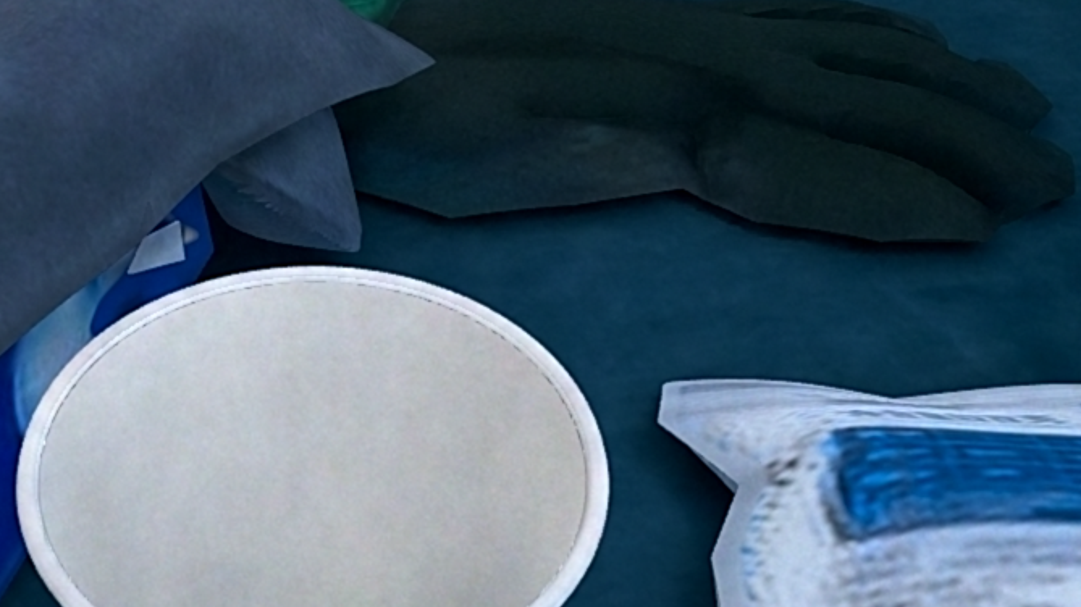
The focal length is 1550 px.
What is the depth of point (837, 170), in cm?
35.7
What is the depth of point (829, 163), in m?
0.36
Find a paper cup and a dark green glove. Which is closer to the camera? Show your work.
Paper cup: pixel (420, 535), depth ~ 24.2 cm
Dark green glove: pixel (567, 100), depth ~ 37.1 cm
Depths: 24.2 < 37.1
Answer: paper cup
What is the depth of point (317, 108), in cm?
30.2
